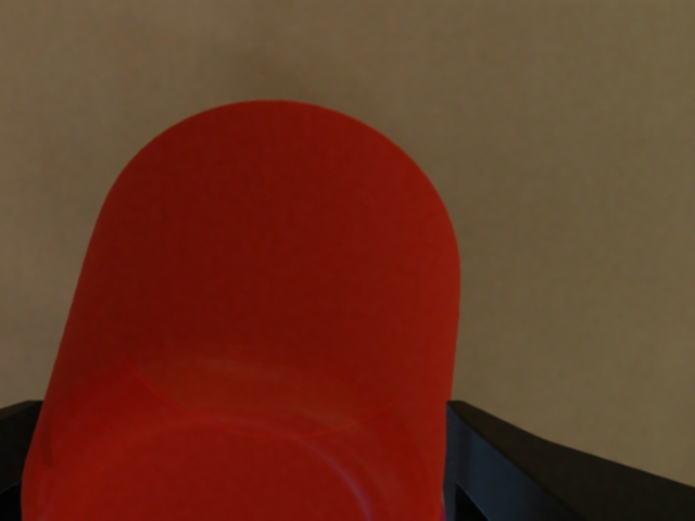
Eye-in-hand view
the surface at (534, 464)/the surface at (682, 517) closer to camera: The surface at (682, 517)
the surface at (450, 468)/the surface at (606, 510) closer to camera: The surface at (606, 510)
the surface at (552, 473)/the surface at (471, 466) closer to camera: The surface at (552, 473)
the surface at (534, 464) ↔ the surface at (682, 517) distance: 0.02 m
